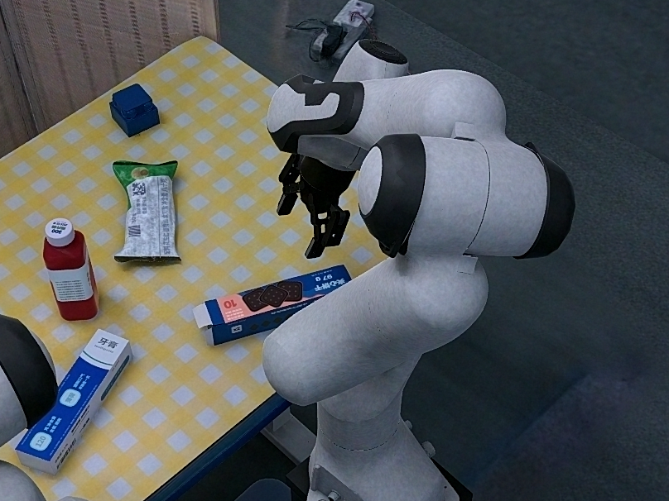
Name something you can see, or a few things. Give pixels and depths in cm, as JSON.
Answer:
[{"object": "dark blue block", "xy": [132, 103], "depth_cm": 217.1}, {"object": "red bottle", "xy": [84, 305], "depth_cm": 190.6}]

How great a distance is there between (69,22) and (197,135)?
50.1cm

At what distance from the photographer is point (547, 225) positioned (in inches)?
46.64

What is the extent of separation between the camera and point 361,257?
2.015 meters

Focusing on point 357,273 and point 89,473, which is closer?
point 89,473

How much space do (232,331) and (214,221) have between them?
0.251 meters

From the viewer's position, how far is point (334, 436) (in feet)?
5.224

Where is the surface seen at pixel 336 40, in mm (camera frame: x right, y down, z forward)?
(6, -583, 3425)

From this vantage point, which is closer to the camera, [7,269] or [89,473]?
[89,473]

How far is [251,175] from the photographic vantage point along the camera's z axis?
2137 mm

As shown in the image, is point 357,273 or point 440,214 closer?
point 440,214

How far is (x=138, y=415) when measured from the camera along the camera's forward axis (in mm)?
1822

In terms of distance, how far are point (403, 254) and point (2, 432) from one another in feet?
1.359

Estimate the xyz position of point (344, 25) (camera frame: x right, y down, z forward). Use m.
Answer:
(0.027, -0.643, 3.511)

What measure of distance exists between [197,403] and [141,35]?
92.1 centimetres

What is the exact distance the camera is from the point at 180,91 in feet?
7.470

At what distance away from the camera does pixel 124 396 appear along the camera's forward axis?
1844 millimetres

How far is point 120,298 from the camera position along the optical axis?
1.964 metres
